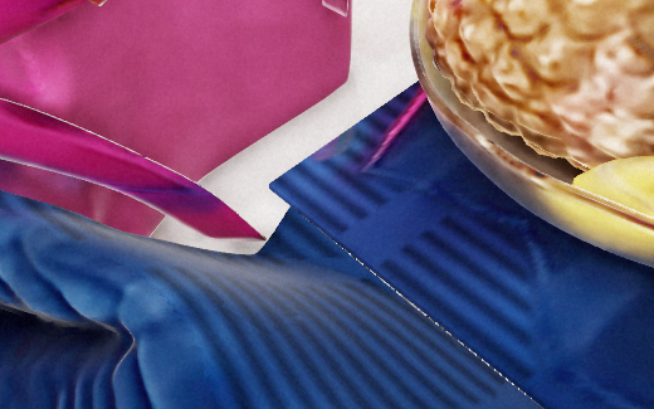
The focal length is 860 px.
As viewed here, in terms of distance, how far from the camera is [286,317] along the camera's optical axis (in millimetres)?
268

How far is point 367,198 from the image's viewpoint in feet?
1.19

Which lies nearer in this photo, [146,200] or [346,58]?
[146,200]

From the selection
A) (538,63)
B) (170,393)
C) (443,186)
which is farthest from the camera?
(443,186)

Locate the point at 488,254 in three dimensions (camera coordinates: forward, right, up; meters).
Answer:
(0.334, 0.063, -0.020)

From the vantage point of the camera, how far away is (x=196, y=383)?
226 mm

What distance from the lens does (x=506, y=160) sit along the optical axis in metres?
0.30

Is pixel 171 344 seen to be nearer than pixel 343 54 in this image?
Yes

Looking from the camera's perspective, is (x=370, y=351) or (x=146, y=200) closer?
(x=370, y=351)

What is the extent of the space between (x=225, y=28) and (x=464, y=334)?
0.15m

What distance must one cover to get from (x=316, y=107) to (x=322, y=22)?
45 mm

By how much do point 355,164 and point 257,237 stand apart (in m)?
0.06

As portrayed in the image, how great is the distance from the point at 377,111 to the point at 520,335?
5.53 inches

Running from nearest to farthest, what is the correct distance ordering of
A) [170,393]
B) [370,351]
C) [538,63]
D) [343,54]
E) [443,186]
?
[170,393], [370,351], [538,63], [443,186], [343,54]

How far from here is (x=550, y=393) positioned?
0.29m

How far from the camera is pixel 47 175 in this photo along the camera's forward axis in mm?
306

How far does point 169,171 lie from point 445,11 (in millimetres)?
121

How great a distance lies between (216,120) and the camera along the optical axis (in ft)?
1.22

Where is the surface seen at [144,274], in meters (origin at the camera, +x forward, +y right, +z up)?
(0.249, -0.052, -0.020)

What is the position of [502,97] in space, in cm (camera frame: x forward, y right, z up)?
(31.7, 6.5, 4.0)

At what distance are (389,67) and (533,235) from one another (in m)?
0.14

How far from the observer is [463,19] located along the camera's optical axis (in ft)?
1.05

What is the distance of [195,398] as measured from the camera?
0.22m
